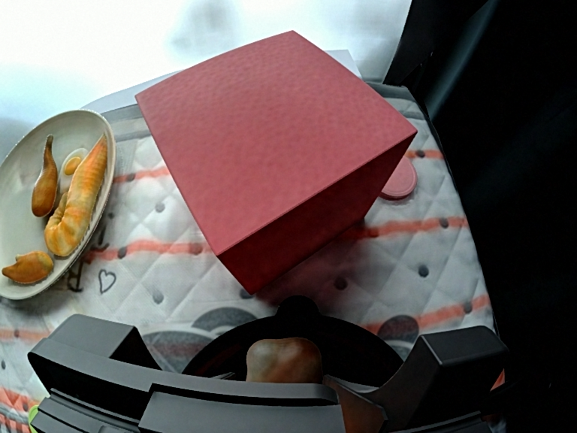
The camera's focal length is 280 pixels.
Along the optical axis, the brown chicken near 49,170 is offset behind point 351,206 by 5 centimeters.
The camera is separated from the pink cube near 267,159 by 10 centimeters.
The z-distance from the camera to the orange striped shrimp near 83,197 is 18 centimeters.
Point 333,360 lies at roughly 16 centimeters from the camera.
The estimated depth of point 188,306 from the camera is 17 centimeters.
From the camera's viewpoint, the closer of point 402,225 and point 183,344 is point 183,344.
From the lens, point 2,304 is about 16 centimeters away.
